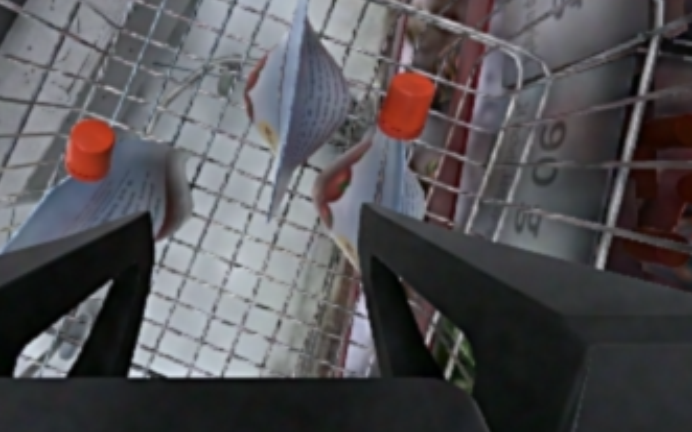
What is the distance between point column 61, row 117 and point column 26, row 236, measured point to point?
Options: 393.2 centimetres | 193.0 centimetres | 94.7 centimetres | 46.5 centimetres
46.5 centimetres
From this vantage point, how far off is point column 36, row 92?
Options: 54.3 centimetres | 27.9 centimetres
27.9 centimetres
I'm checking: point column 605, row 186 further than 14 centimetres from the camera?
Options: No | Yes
Yes
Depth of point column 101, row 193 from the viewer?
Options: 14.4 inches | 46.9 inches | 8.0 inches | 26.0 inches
8.0 inches
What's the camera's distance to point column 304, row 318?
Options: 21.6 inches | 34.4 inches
34.4 inches
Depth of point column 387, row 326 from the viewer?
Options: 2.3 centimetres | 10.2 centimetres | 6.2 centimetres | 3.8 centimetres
10.2 centimetres
